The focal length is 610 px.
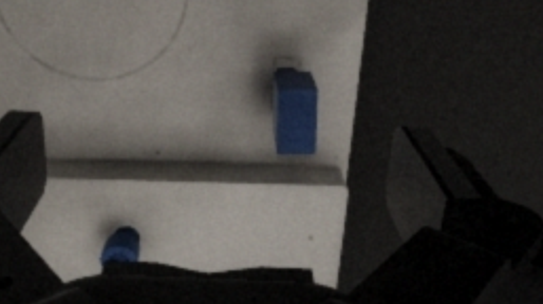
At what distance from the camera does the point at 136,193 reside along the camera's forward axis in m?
0.20

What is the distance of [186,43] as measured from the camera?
0.20 meters

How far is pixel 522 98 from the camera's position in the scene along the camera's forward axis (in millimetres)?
223

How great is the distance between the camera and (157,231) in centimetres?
21.2

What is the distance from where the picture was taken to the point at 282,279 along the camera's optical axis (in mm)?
91

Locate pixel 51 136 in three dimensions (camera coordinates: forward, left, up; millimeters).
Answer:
(208, 77, 6)

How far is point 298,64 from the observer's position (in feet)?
0.67

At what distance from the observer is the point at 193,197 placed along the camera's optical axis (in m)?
0.21

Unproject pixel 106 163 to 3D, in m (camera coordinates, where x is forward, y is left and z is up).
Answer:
(0.211, 0.058, -0.004)

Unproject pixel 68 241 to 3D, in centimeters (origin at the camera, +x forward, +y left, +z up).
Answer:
(21.1, 7.1, -3.1)

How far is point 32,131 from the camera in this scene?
0.450 ft

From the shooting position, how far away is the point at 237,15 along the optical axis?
0.637 feet
